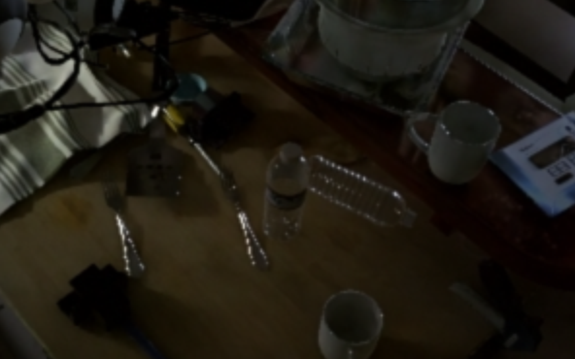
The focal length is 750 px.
The camera is separated from the black blocky stand @ (86, 299) by 1047 mm.
The camera is separated from the surface at (253, 313) by 1108 mm.
The camera is separated from the clear plastic bottle @ (385, 214) by 1181 mm.
The camera is separated from the surface at (191, 253) by 1164 mm.
The camera is separated from the surface at (195, 330) by 1082 mm.
